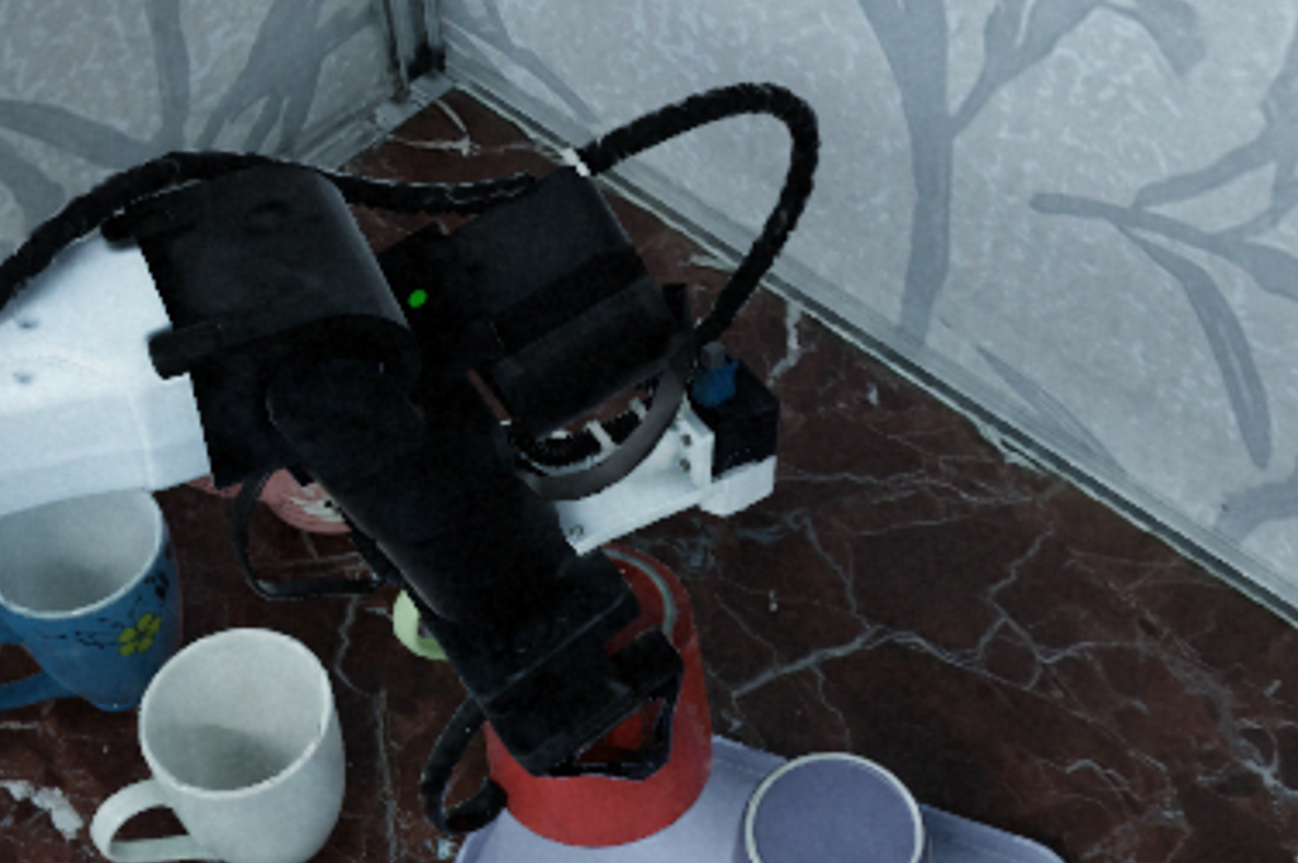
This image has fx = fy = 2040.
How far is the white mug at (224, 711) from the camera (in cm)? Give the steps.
Real size: about 9.9 cm
Endpoints: (213, 859), (230, 631)
Size in pixels = sqrt((230 - 213)^2 + (859 - 631)^2) = 229 px
Distance = focal length * real size / size in pixels = 2040 * 9.9 / 229 = 88.2 cm
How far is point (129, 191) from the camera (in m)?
0.59
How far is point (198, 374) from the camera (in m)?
0.56
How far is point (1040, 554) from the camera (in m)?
1.02
